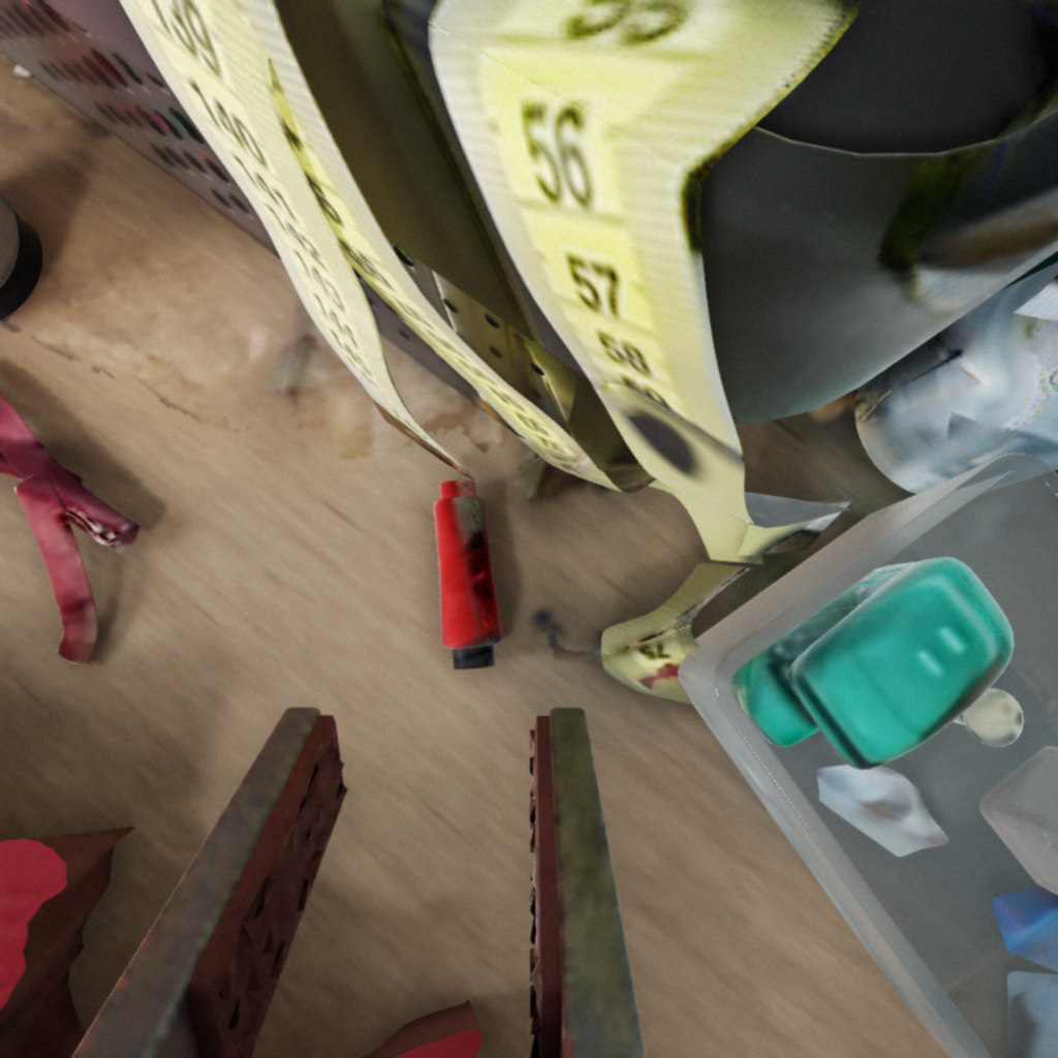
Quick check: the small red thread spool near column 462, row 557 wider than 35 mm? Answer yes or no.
no

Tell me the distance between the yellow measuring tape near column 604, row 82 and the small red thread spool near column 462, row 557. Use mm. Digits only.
131

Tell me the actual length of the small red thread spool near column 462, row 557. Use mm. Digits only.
51

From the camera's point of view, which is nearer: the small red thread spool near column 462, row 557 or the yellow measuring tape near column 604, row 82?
yellow measuring tape

